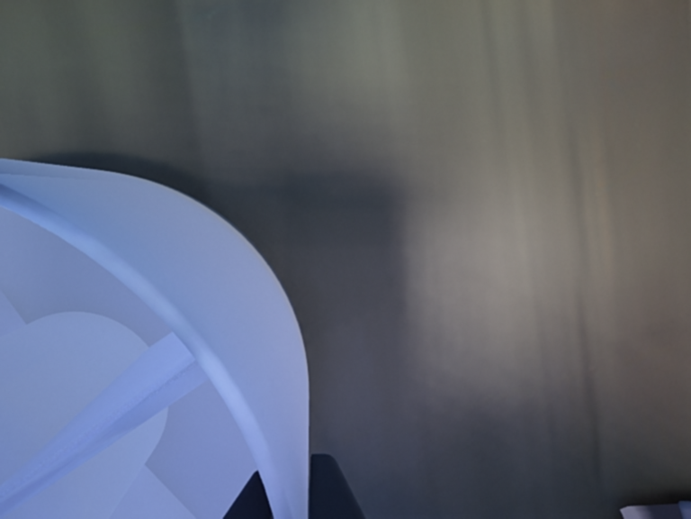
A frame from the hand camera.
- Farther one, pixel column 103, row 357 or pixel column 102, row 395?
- pixel column 103, row 357
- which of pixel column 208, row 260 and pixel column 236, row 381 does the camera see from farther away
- pixel column 208, row 260
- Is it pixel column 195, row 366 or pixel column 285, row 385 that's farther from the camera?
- pixel column 285, row 385
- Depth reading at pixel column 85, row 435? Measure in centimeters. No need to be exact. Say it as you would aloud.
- nine centimetres
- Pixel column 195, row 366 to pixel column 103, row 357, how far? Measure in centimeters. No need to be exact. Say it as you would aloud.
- eight centimetres
